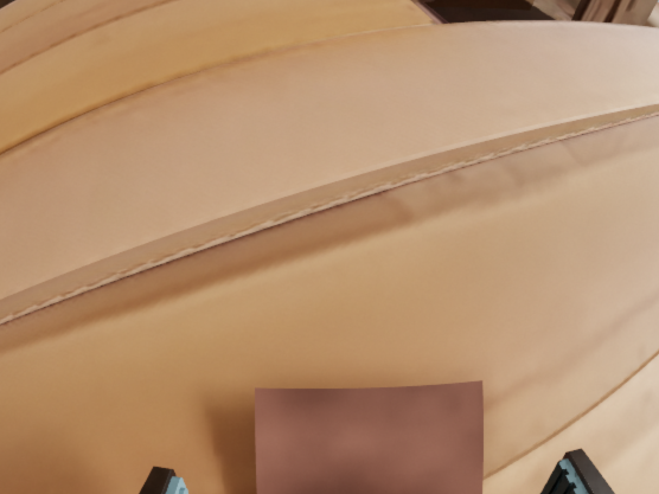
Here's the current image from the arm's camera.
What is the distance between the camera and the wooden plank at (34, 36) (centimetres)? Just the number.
22.9
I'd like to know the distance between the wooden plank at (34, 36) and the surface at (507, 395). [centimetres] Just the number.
39.8
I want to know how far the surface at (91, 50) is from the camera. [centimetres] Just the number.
20.4
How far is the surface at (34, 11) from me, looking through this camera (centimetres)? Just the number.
25.9
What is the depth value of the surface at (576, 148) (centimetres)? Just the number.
15.9
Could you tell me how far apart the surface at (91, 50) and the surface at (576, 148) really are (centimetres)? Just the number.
29.4
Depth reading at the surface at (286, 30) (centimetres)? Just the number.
20.1
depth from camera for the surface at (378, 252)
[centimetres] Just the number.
13.3
